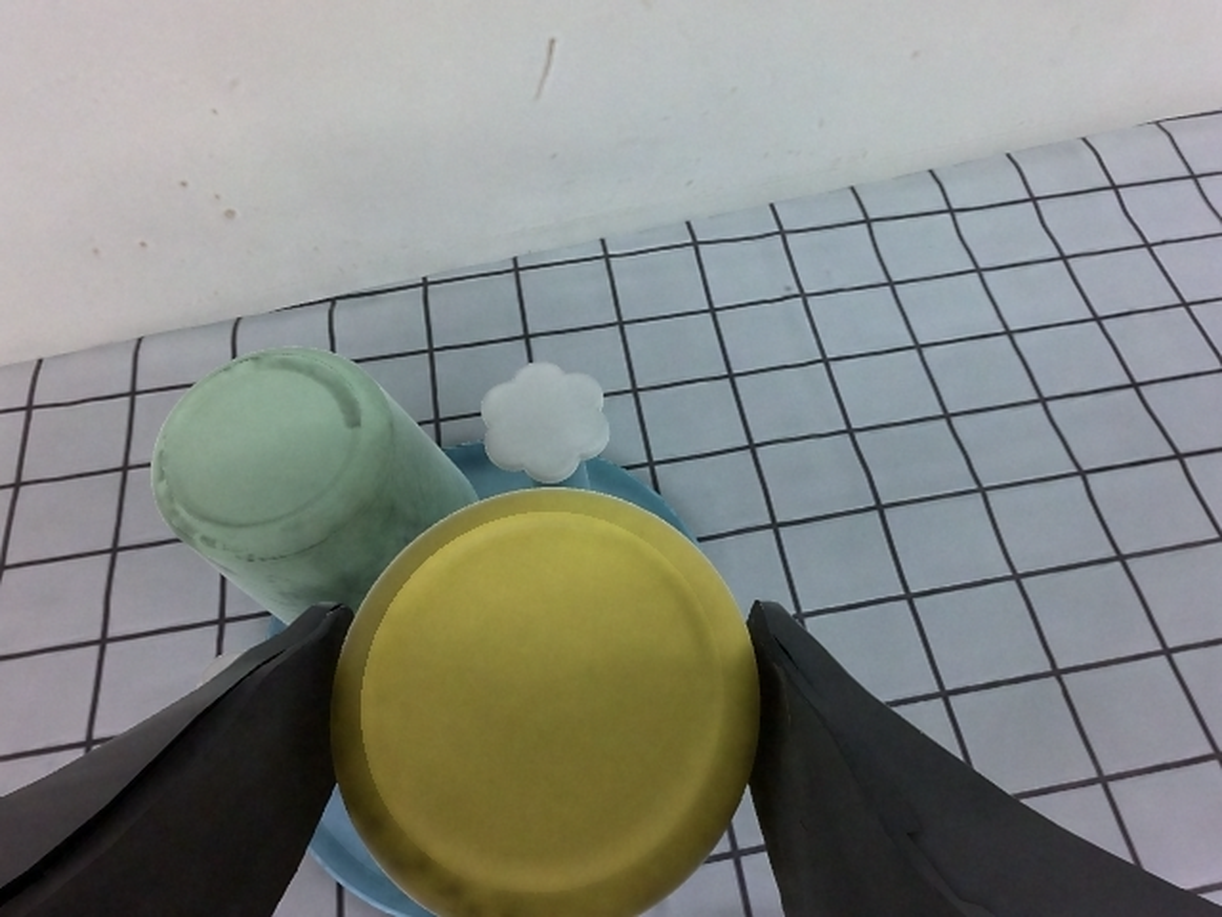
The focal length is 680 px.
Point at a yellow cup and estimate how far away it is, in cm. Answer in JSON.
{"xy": [543, 770], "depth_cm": 8.4}
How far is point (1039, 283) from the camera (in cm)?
34.9
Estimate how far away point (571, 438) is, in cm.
16.4
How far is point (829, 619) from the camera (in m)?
0.28
